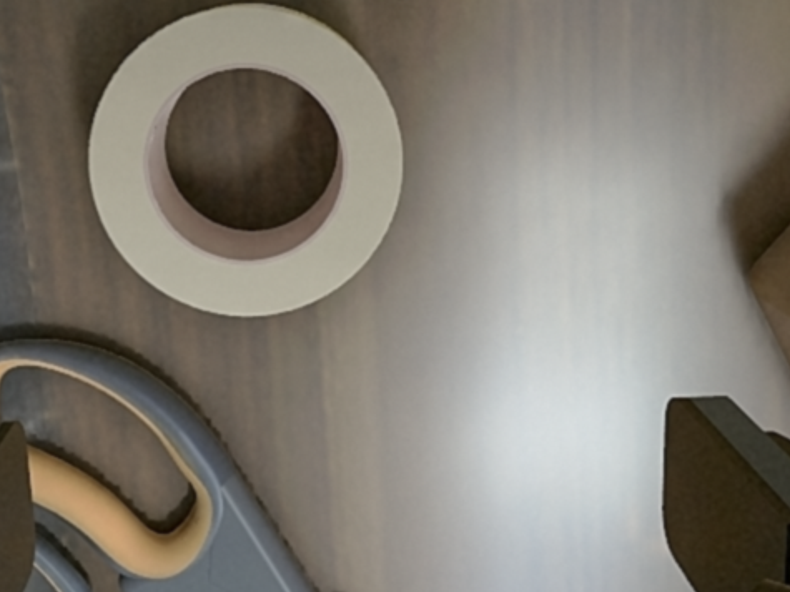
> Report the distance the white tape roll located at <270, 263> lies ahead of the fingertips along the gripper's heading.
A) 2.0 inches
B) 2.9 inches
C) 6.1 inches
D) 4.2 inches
B) 2.9 inches
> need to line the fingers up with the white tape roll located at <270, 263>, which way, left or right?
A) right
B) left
B) left
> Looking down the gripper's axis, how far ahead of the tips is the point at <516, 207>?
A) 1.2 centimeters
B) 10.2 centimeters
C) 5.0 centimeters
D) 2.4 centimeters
B) 10.2 centimeters
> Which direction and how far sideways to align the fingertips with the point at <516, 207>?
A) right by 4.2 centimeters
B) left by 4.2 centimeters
A) right by 4.2 centimeters
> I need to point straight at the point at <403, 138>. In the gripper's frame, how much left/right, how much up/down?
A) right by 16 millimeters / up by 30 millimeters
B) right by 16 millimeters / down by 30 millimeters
A) right by 16 millimeters / up by 30 millimeters
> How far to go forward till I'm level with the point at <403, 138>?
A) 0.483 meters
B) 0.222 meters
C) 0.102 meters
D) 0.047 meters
C) 0.102 meters
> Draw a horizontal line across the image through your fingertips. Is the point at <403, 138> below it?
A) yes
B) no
B) no
